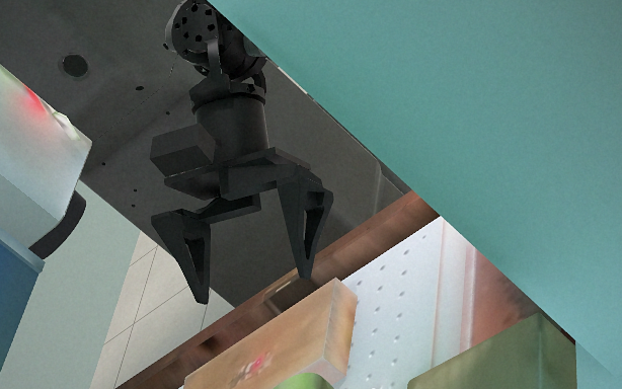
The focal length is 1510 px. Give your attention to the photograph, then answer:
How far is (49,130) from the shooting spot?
43.68 inches

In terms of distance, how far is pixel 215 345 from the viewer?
4.933 feet

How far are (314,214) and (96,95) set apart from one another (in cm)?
34.0

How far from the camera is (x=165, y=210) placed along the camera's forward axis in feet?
5.294

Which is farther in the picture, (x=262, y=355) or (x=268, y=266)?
(x=268, y=266)

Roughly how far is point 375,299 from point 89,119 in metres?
0.429

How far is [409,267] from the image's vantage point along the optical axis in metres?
1.195

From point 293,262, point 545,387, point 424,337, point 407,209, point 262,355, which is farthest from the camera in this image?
point 293,262

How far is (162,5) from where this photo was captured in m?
1.552

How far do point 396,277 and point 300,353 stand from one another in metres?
0.099

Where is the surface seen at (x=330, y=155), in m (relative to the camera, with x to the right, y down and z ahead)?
(0.022, -0.043, 1.650)

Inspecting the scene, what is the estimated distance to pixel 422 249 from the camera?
1.198 metres

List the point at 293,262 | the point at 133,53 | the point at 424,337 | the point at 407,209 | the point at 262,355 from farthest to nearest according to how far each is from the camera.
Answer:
the point at 293,262 → the point at 133,53 → the point at 407,209 → the point at 262,355 → the point at 424,337

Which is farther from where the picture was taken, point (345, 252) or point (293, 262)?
point (293, 262)

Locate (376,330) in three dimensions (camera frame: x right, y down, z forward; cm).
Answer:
(5.1, 10.6, 116.8)

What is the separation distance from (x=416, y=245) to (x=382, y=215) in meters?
0.184

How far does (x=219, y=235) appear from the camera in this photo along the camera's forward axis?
162.7 centimetres

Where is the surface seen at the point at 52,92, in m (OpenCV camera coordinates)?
(-0.251, -0.099, 1.461)

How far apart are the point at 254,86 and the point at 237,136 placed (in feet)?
0.157

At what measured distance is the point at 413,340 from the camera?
1.117 metres

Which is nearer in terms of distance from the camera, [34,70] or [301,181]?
[301,181]

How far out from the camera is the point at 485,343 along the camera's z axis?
1.001m

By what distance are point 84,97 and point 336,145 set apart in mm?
328
